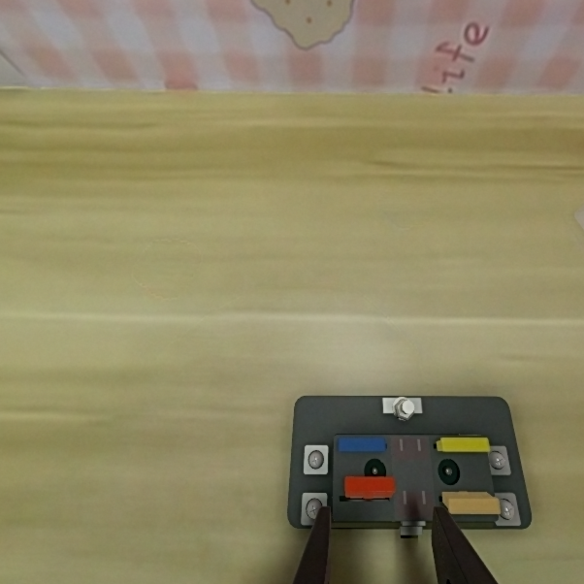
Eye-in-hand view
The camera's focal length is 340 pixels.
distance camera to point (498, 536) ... 14.6 centimeters
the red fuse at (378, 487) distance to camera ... 13.1 centimeters
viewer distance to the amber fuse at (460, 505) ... 12.5 centimeters
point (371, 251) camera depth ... 19.4 centimeters
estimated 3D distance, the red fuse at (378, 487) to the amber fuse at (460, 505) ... 2.9 centimeters
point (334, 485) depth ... 14.5 centimeters
